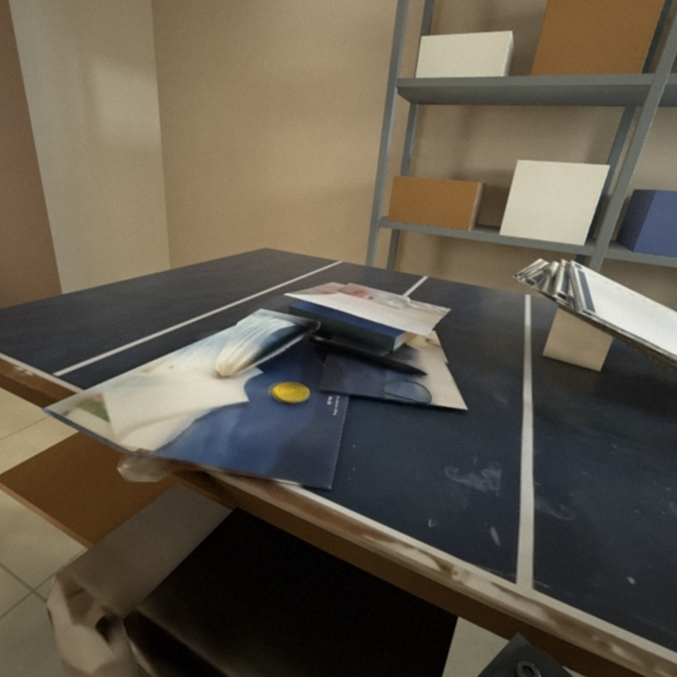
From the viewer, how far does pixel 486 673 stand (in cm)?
16.9

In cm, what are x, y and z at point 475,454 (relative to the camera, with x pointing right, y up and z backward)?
(11.1, -9.5, -32.9)

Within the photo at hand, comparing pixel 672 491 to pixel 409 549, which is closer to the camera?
pixel 409 549

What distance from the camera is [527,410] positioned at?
0.402m

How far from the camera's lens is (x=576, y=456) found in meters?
0.340

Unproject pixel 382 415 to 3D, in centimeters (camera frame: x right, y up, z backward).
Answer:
(4.0, -7.1, -36.7)

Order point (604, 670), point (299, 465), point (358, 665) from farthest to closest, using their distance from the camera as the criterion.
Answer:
point (358, 665) → point (299, 465) → point (604, 670)

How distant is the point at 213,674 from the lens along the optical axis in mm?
318

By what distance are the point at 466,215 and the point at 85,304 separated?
1.460 meters

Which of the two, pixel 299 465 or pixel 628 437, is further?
pixel 628 437

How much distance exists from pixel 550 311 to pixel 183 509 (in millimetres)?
679

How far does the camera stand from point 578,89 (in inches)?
54.96

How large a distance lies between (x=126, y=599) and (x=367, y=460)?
0.960 feet

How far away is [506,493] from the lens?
0.291 metres

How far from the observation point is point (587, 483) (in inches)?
12.26

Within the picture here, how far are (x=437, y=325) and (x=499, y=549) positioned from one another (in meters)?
0.392

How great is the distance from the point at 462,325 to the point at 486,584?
1.441 ft

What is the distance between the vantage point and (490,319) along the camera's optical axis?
2.156 ft

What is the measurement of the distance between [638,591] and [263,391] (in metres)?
0.298

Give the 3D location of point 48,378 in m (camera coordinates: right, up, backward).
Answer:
(-0.281, -0.038, -0.365)

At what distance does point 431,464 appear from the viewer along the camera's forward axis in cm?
31.1

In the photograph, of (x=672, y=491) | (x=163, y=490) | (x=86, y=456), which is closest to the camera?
(x=672, y=491)

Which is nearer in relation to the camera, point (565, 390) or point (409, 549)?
point (409, 549)
